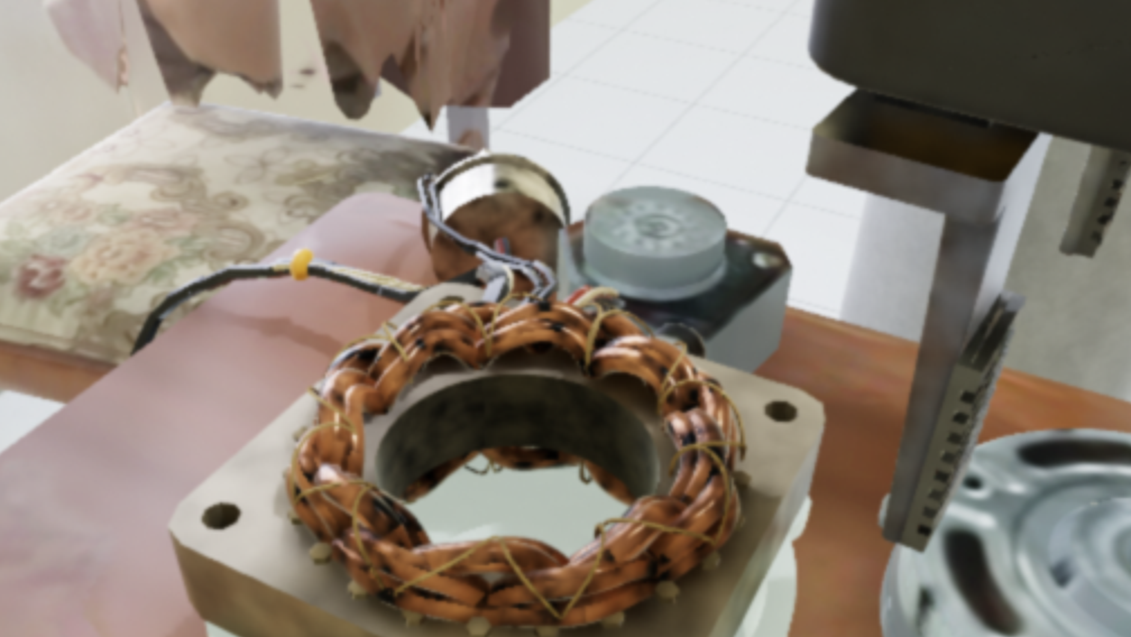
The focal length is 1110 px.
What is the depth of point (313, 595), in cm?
18.5
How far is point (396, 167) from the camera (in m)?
0.965
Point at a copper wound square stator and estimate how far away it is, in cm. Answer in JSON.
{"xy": [660, 602], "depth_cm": 18.5}
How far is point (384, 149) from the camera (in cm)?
98.6
